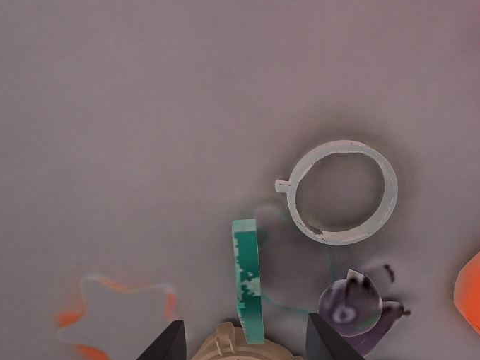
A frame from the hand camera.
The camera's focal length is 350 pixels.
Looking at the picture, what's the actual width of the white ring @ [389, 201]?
4.1cm
